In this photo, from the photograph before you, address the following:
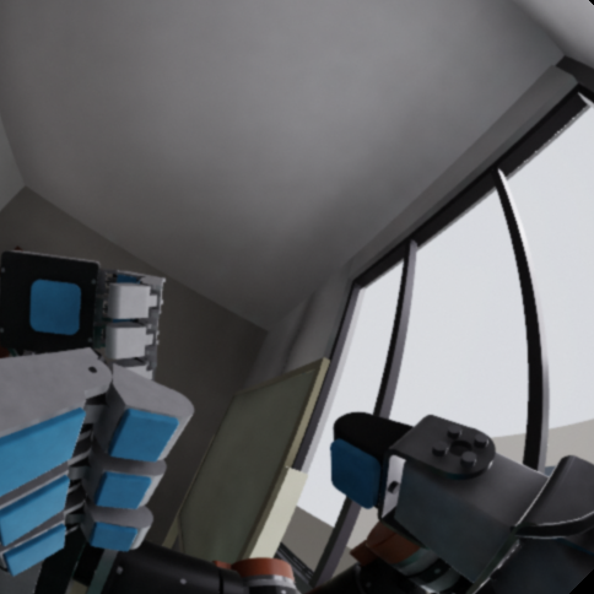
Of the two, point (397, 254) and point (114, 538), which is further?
point (397, 254)

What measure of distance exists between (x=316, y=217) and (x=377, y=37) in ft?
3.765

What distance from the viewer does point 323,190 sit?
1605mm

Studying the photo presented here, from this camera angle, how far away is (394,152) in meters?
1.255

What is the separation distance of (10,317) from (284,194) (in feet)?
5.523

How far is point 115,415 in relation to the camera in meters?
0.071

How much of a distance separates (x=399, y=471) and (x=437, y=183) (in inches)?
58.53

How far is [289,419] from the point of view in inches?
31.62

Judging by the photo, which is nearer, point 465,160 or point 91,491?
point 91,491

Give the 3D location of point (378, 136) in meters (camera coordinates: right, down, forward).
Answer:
(0.403, -0.766, 1.215)

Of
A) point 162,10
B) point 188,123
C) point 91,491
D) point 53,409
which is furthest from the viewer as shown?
point 188,123

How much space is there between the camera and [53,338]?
0.222m

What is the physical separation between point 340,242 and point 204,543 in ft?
5.982

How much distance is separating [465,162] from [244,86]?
112.9 cm

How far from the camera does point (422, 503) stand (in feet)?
0.185

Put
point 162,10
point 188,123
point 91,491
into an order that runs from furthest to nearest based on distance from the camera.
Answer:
point 188,123, point 162,10, point 91,491

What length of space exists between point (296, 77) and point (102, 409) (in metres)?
1.460

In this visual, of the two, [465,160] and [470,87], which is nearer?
[470,87]

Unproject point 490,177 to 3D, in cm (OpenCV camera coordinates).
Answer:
(79.4, -47.4, 92.9)

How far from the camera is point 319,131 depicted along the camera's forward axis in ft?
4.256

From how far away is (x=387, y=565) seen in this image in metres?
0.232

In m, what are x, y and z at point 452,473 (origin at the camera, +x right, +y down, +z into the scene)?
(0.035, 0.039, 0.050)

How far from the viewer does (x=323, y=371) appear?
2.604ft
